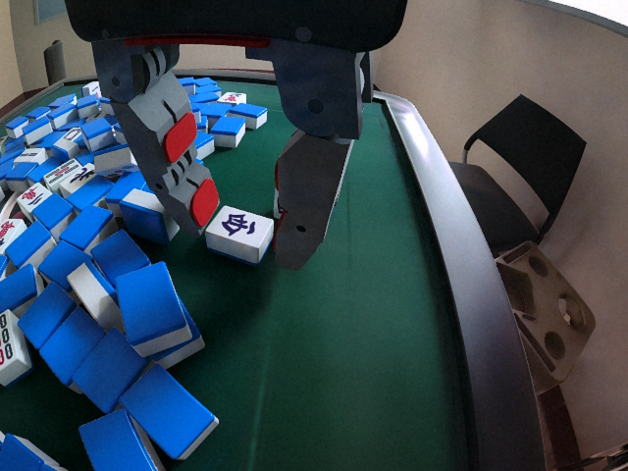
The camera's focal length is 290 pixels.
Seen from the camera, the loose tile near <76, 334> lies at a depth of 0.13 meters.
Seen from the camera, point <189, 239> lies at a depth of 0.23 meters.
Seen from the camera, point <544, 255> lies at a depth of 0.75 meters.
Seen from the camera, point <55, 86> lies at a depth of 0.48 meters.
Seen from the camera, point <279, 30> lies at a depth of 0.07 meters.
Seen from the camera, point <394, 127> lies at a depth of 0.45 meters.
